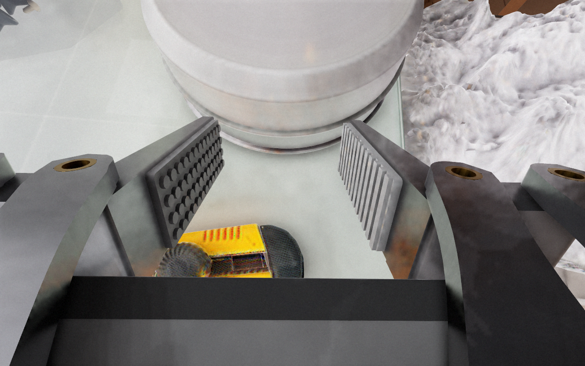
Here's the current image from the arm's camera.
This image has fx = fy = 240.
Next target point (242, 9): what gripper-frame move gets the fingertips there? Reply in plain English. Getting the fingertips onto point (242, 9) requires moving 0.018 metres to the left, 0.054 metres up and 0.031 metres forward.
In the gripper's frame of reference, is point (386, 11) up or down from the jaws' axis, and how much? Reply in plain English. To line the gripper up with point (386, 11) in its own frame, it must move 0.053 metres up.
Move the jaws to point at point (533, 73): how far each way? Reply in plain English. The alignment correction needed for point (533, 73) in the gripper frame is 0.208 metres to the right and 0.022 metres up.
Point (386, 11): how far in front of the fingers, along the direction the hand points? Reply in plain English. Looking down the gripper's axis, the fingertips are behind point (386, 11) by 0.033 metres.
